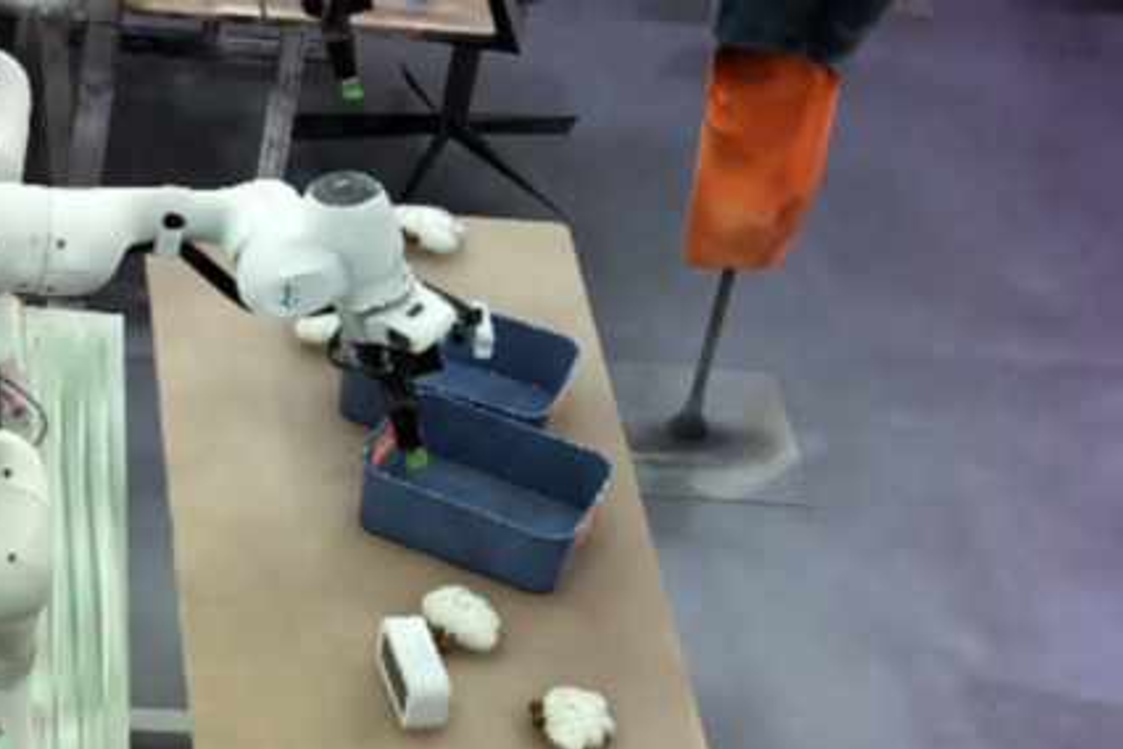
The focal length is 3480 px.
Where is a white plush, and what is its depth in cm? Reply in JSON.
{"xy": [575, 708], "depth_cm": 398.3}
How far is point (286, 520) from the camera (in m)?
4.243
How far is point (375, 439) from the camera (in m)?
4.246
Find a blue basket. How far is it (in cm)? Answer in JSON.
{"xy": [499, 497], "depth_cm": 432.2}
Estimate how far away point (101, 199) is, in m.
3.603
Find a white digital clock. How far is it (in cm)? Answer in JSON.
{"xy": [404, 650], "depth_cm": 397.1}
